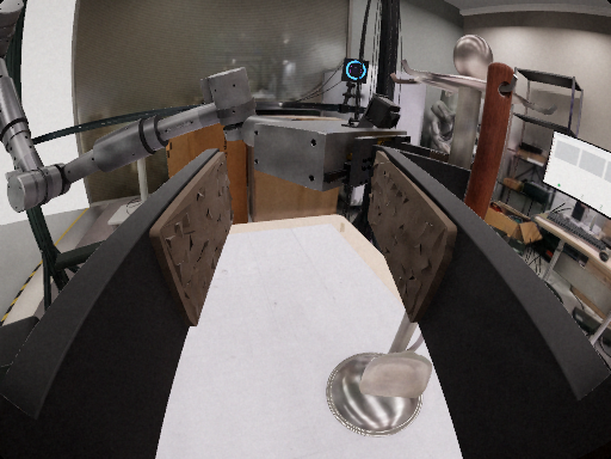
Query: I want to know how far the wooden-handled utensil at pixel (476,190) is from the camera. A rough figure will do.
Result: Around 5 inches.
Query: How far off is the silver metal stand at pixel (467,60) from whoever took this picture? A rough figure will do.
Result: Around 5 inches.
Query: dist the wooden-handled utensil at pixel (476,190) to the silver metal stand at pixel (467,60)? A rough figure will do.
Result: Around 4 inches.
